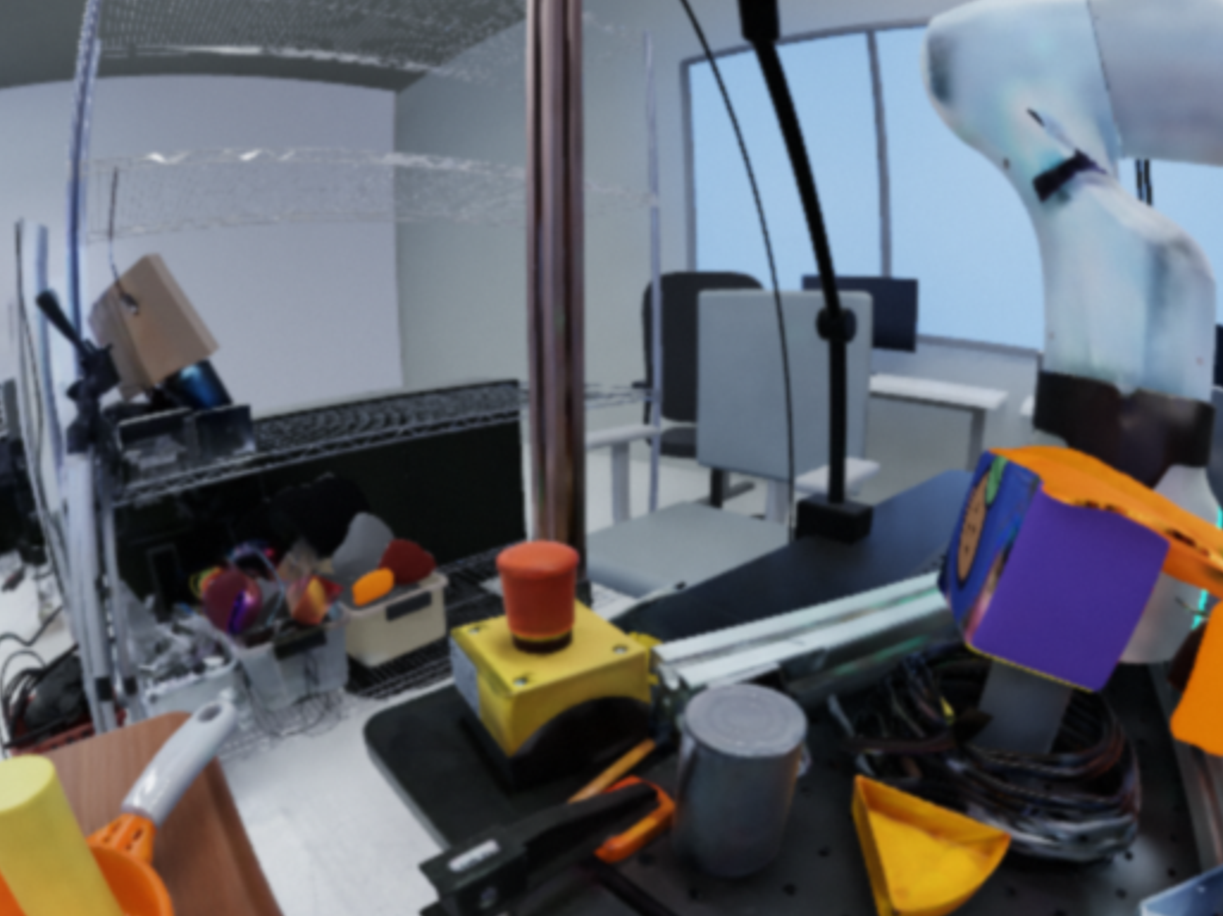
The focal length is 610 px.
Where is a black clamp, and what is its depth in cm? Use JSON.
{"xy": [556, 840], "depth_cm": 19.8}
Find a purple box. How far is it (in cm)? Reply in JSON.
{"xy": [1064, 619], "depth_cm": 17.5}
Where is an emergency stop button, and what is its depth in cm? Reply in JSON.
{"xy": [539, 697], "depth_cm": 25.5}
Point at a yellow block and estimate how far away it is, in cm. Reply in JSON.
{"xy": [44, 888], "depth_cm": 9.3}
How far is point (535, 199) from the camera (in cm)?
32.2
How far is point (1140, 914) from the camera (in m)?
0.129
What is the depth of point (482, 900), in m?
0.172
